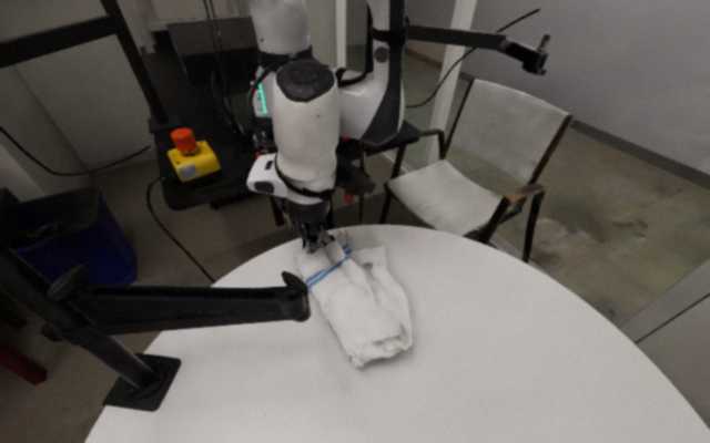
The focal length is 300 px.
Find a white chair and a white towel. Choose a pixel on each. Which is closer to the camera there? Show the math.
White chair: pixel (457, 206), depth ≈ 125.2 cm
White towel: pixel (384, 316), depth ≈ 51.2 cm
Compare the depths: 51.2 < 125.2
Closer to the camera: white towel
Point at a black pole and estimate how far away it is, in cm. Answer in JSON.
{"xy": [151, 387], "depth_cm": 46.6}
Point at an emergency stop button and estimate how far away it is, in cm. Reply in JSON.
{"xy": [185, 136], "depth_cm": 55.1}
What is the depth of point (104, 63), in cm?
172.7
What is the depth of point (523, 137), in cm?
116.2
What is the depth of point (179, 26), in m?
1.198
